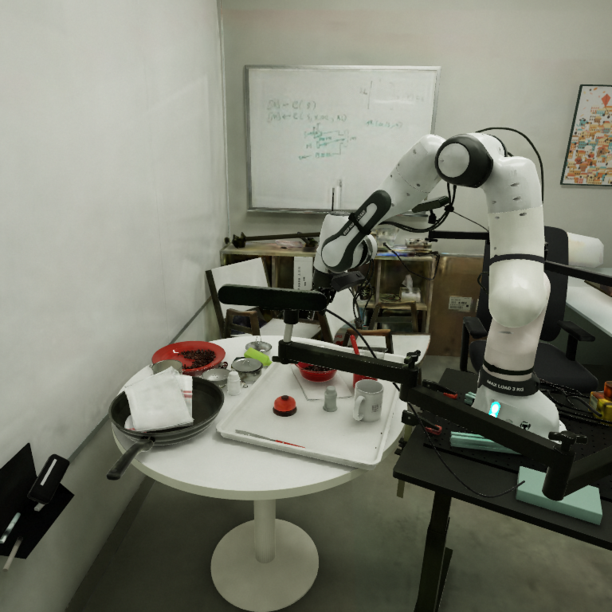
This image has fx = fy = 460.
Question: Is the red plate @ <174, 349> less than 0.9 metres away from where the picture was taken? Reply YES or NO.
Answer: NO

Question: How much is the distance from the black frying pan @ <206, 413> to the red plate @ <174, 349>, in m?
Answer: The distance is about 0.46 metres.

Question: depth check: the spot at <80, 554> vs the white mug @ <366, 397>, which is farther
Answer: I'd go with the spot at <80, 554>.

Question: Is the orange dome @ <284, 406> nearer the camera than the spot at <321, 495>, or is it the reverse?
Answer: I'd say the orange dome @ <284, 406>.

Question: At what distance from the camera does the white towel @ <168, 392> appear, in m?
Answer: Its depth is about 1.29 metres.

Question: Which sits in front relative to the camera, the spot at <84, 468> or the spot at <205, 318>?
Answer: Looks like the spot at <84, 468>.

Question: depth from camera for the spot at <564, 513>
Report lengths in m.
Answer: I'd estimate 0.91 metres.

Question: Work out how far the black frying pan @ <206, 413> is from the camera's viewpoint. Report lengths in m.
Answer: Maybe 1.34 metres.

